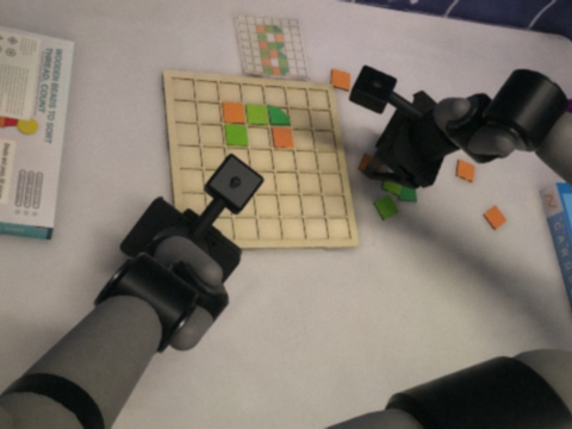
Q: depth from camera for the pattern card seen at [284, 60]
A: 96.6 centimetres
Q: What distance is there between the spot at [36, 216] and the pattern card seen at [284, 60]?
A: 38.2 centimetres
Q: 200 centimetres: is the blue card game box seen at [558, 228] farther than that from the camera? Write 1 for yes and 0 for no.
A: 0
